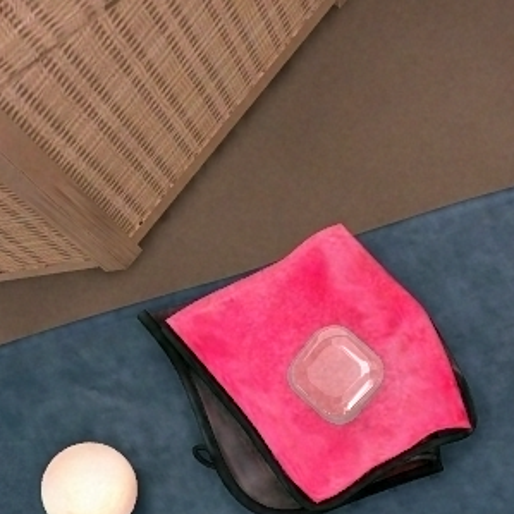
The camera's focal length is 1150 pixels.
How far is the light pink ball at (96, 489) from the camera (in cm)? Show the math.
Actual size ≈ 6.2 cm
Edges: (41, 489), (137, 489)
Size in pixels = 137 - 41 = 96 px
Distance = focal length * actual size / size in pixels = 1150 * 6.2 / 96 = 74.3 cm
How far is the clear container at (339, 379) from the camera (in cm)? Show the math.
Actual size ≈ 5.4 cm
Edges: (304, 347), (369, 401)
Size in pixels = sqrt((369 - 304)^2 + (401 - 347)^2) = 85 px
Distance = focal length * actual size / size in pixels = 1150 * 5.4 / 85 = 73.1 cm
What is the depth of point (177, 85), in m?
1.428
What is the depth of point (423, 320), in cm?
75.0
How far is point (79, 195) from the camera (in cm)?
140.2
